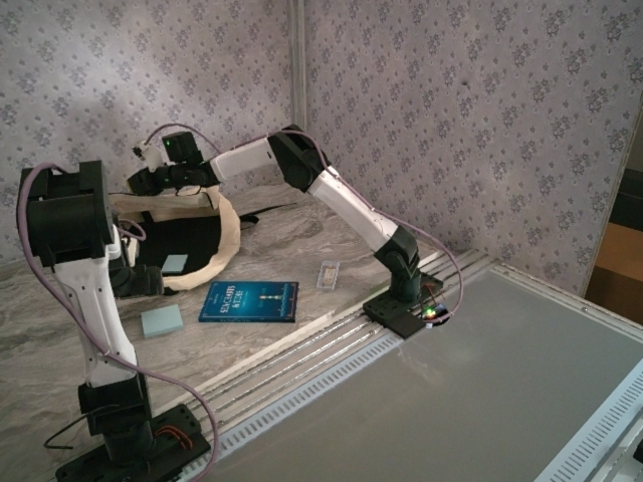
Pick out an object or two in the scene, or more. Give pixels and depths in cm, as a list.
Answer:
- blue book (252,299): 106.7 cm
- light blue square block (160,321): 100.2 cm

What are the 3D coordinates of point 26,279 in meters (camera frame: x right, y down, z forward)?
(-0.710, 0.093, 1.163)

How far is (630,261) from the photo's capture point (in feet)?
4.036

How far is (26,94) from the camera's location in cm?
114.1

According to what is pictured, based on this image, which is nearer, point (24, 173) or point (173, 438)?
point (24, 173)

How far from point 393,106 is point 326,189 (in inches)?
18.71

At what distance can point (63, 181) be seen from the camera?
0.612 metres

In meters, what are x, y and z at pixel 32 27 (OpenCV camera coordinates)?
(-0.658, -0.486, 1.100)

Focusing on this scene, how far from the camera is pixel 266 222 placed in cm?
141.7

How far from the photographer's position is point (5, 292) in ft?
3.663

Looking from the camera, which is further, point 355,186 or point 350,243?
point 355,186

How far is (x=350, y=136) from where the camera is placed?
1512 millimetres

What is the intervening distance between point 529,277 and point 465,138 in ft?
1.223

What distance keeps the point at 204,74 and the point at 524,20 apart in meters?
0.863

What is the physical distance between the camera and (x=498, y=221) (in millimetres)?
1193

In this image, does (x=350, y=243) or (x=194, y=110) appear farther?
(x=194, y=110)

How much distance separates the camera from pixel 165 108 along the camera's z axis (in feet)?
4.485

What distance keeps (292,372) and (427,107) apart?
0.762 m
